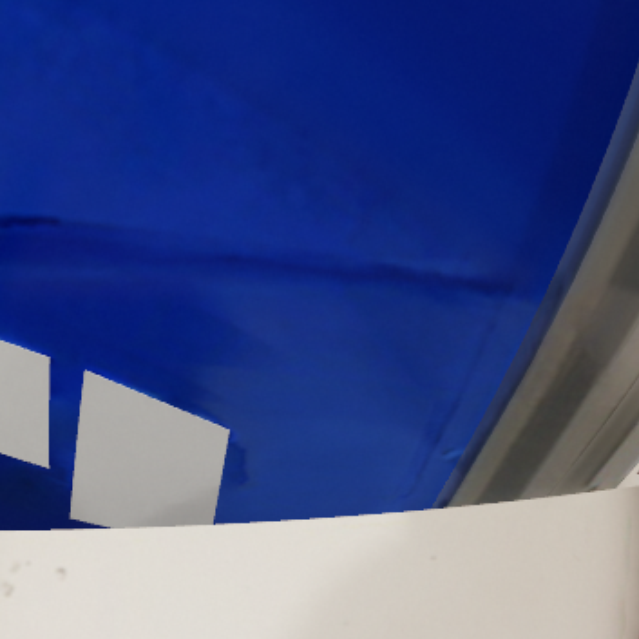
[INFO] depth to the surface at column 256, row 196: 132mm.
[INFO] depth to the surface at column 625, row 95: 126mm.
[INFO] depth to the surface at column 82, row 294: 141mm.
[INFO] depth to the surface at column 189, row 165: 123mm.
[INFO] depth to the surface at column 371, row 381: 183mm.
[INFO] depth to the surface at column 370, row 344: 172mm.
